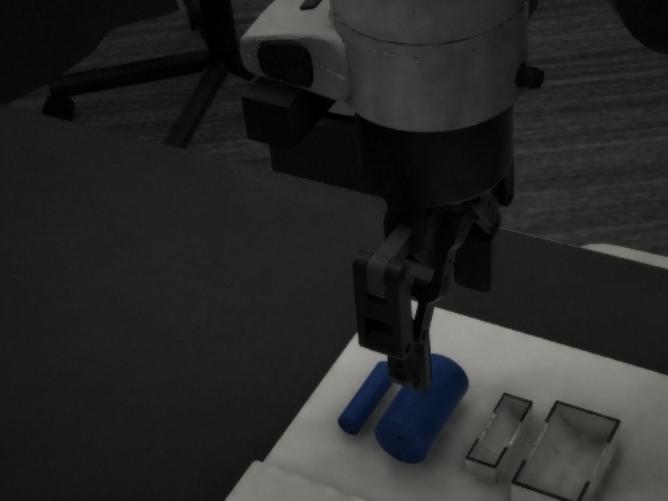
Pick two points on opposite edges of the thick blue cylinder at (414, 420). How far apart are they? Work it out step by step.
True size ≈ 6.6 cm
Opposite edges: (391, 455), (454, 361)
Apparent size = √((454 - 391)² + (455 - 361)²) = 113 px
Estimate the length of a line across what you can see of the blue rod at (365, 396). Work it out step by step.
True size ≈ 1.5 cm
Opposite edges: (357, 391), (378, 405)
Apparent size = √((378 - 357)² + (405 - 391)²) = 25 px
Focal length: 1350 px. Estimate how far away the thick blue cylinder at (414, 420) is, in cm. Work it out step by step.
Distance = focal length × true size / apparent size = 1350 × 6.6 / 113 = 78.8 cm
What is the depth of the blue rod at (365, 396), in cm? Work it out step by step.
Distance = focal length × true size / apparent size = 1350 × 1.5 / 25 = 81.0 cm
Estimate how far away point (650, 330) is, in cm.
84.4
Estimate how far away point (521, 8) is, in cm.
58.2
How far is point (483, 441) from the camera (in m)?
0.772
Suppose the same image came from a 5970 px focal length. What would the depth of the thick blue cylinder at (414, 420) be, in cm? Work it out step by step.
Distance = focal length × true size / apparent size = 5970 × 6.6 / 113 = 348.7 cm
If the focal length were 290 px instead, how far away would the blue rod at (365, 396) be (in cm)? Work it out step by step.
Distance = focal length × true size / apparent size = 290 × 1.5 / 25 = 17.4 cm
